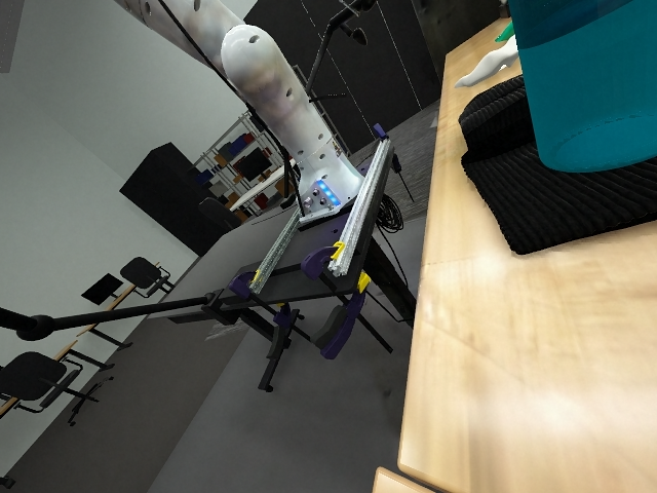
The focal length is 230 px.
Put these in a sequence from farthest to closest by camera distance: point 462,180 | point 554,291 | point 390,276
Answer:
point 390,276, point 462,180, point 554,291

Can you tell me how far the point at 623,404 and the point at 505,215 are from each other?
5.93 inches

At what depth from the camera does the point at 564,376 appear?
13.3cm

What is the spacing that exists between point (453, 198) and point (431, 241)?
0.260 feet

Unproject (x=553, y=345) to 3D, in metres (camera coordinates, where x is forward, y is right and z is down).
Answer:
(0.145, 0.141, 0.062)

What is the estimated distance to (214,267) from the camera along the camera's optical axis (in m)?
1.067

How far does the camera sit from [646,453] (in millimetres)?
102

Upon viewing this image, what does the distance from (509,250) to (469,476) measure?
170mm

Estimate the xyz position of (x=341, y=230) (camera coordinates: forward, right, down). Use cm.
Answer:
(53.1, 2.9, -3.7)

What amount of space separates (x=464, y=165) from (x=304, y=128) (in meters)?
0.340

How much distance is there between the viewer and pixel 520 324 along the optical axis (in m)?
0.163

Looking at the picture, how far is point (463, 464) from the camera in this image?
0.432ft

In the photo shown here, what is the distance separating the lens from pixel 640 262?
0.149 meters

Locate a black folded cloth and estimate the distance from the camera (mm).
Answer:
(511, 173), 251 mm

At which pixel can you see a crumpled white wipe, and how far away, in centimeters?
[509, 51], 48.1 centimeters

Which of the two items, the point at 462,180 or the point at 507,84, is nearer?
the point at 462,180

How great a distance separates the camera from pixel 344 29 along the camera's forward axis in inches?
28.45

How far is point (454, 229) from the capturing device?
0.265 m

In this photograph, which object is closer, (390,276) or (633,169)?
(633,169)
